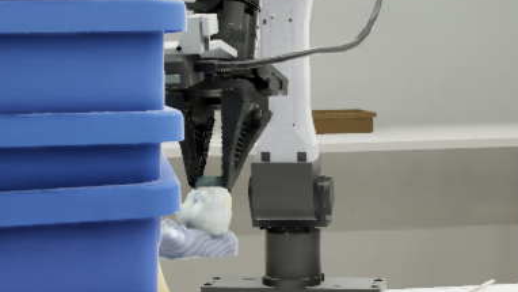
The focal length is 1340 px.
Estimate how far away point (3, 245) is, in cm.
60.7
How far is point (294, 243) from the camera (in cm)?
144.8
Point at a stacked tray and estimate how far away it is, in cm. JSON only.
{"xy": [53, 40], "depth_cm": 59.9}
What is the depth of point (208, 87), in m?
1.096
